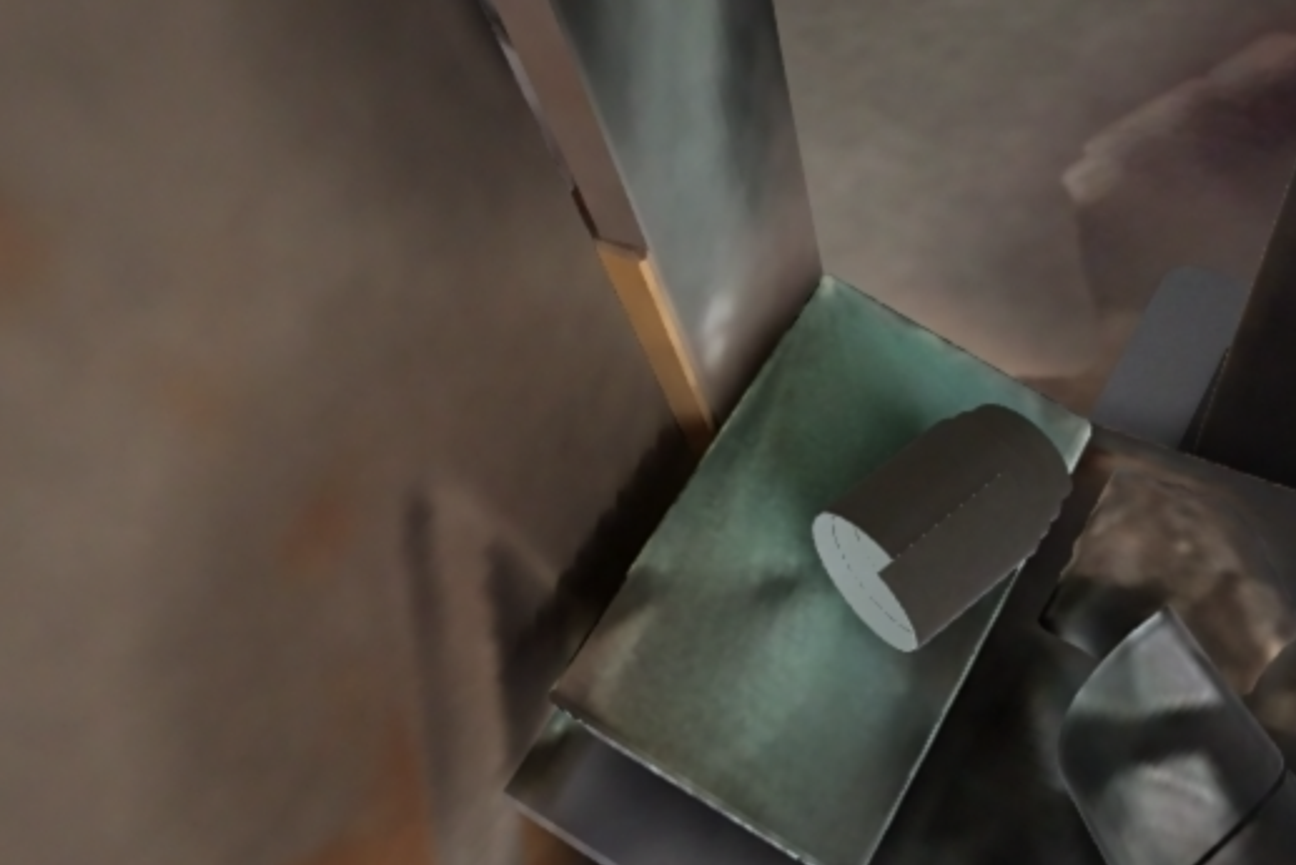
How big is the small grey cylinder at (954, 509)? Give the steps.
True size ~ 5.3 cm
Edge pixels: (845, 599), (1045, 436)
Size in the image = sqrt((1045 - 845)**2 + (599 - 436)**2) = 258 px
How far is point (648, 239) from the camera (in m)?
0.181
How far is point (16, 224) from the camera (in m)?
0.105
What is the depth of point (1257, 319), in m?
0.938
